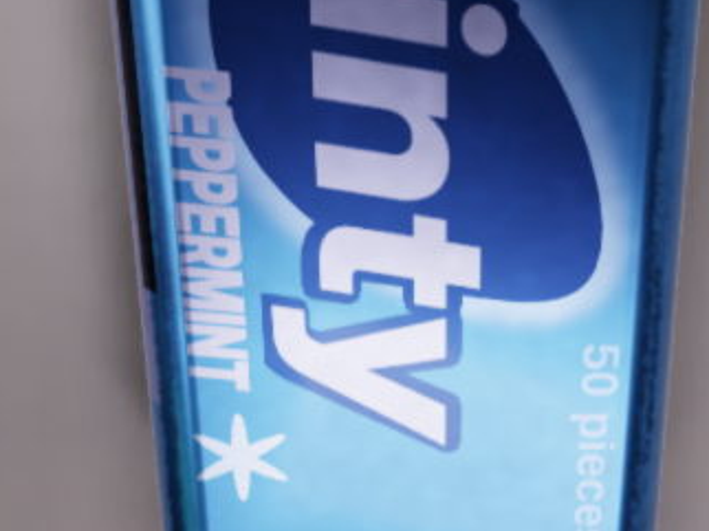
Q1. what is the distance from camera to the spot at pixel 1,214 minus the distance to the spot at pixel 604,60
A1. 1.0 in

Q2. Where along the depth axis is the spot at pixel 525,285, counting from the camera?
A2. 4.6 in

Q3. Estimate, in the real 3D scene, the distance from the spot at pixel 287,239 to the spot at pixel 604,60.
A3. 1.0 in

